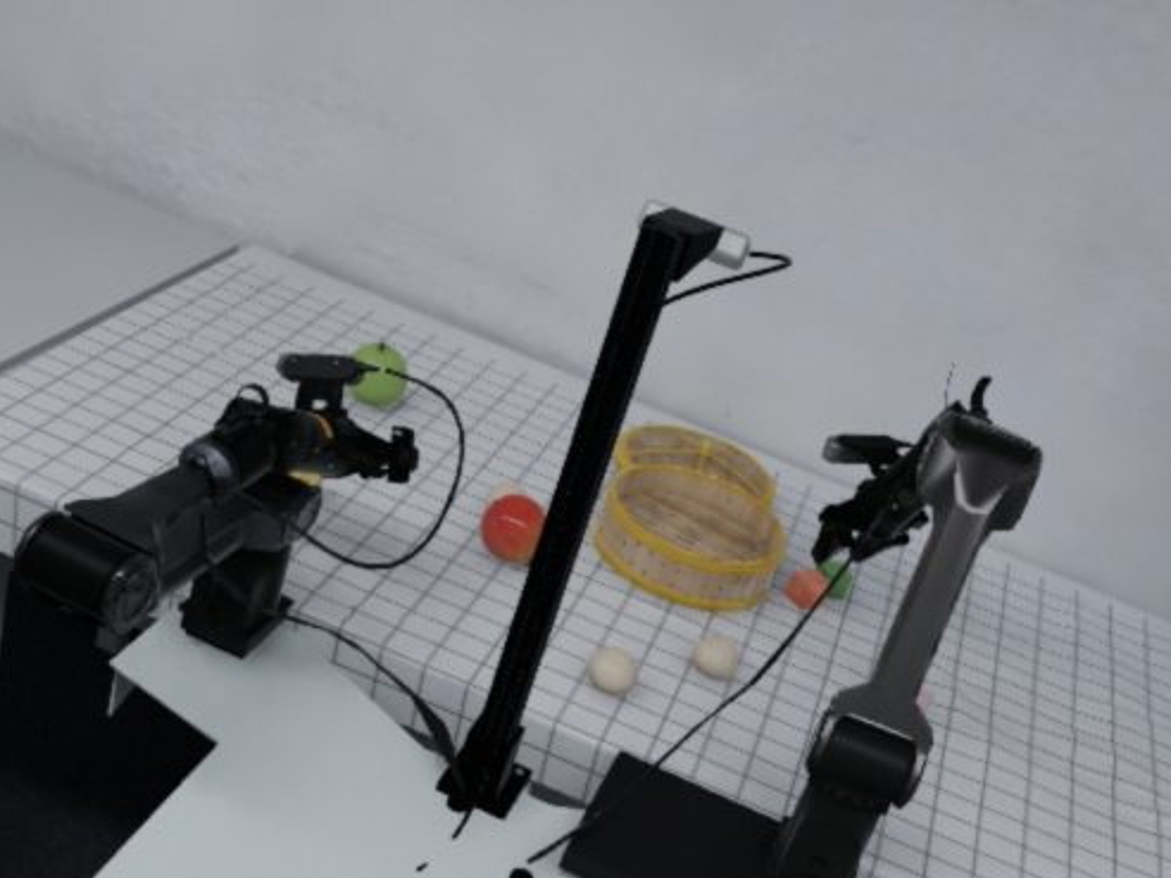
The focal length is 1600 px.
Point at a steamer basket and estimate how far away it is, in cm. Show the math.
Location: (672, 508)
Edge pixels: (602, 507), (775, 569)
Size in pixels = √((775 - 602)² + (569 - 507)²) = 184 px
True size ≈ 21.3 cm
Depth = focal length × true size / size in pixels = 1600 × 21.3 / 184 = 185.2 cm
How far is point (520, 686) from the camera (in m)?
1.404
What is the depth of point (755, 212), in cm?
210.5
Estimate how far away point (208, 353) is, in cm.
203.4
